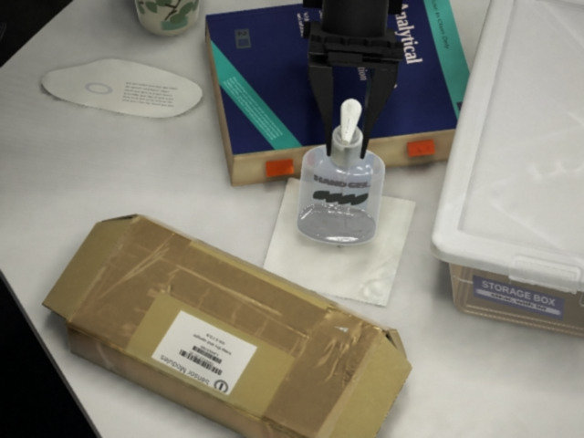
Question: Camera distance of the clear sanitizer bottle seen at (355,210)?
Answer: about 164 cm

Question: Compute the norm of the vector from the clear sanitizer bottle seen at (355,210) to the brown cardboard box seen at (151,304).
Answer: about 20 cm

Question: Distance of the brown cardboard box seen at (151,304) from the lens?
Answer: about 161 cm

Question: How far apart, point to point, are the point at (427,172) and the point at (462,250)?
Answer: about 22 cm

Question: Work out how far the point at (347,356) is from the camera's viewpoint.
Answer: about 158 cm

